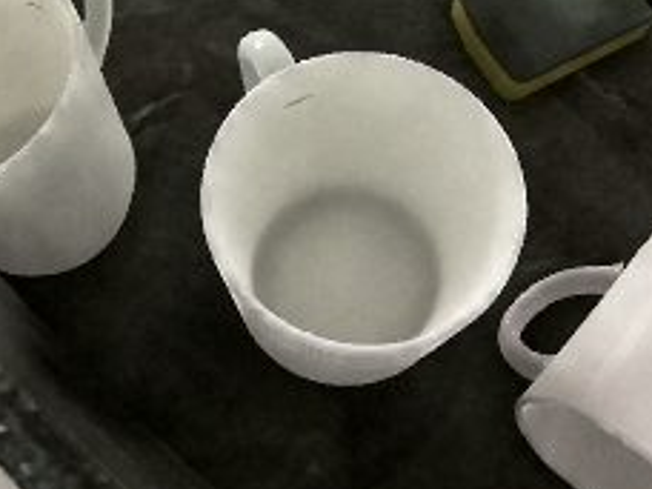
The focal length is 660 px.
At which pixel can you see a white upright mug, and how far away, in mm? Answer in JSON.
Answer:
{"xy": [30, 98], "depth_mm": 236}

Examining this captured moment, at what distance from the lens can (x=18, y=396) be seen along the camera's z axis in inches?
4.89

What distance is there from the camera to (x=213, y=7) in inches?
10.87

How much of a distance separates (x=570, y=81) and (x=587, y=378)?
0.150m

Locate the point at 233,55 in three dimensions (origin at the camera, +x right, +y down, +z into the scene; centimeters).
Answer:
(-3.9, -7.9, 26.8)

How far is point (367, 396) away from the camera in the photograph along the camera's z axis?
0.228 meters

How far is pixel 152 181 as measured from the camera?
0.249 m

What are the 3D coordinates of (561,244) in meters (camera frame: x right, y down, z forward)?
(0.092, 0.001, 0.248)

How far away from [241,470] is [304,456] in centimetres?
2.2

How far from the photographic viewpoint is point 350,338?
8.95 inches

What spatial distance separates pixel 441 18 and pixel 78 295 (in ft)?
0.633

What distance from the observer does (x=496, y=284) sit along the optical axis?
14.9 centimetres

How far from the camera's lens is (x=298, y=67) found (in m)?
0.165

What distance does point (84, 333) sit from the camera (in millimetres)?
230
